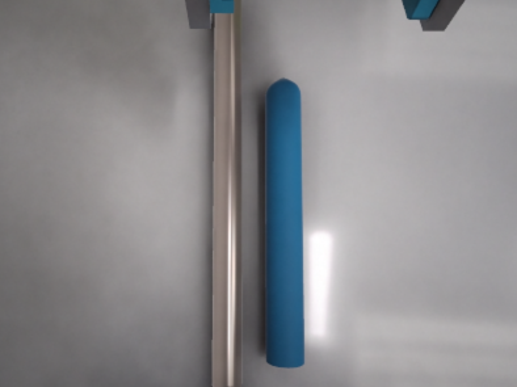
Measured along its longest side, the blue handle grip is about 9 cm.
The silver metal telescoping rod is at a depth of 11 cm.
